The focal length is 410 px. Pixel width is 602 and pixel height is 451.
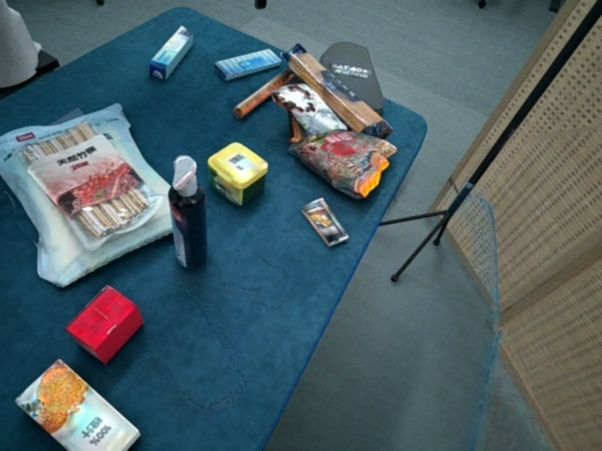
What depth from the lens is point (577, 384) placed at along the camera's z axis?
1136 millimetres

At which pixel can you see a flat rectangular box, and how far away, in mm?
(323, 224), 681 mm

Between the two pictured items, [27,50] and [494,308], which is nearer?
[27,50]

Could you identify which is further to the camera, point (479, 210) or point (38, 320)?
point (479, 210)

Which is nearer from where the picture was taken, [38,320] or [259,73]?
[38,320]

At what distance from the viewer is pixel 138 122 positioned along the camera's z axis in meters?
0.766

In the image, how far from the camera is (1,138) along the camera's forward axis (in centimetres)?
68.8

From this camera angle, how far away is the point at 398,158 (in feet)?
2.711

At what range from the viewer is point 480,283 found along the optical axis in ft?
4.968

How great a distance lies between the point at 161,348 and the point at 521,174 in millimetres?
1188

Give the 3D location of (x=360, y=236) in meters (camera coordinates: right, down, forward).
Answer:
(0.100, 0.019, 0.691)

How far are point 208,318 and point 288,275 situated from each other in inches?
5.28

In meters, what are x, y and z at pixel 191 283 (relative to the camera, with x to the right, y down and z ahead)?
(-0.158, 0.085, 0.589)

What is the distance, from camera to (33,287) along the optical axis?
1.798 feet

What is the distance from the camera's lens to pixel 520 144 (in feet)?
4.128

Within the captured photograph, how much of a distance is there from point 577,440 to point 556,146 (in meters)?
0.823

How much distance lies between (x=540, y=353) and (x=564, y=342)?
0.109m

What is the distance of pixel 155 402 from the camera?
49.0cm
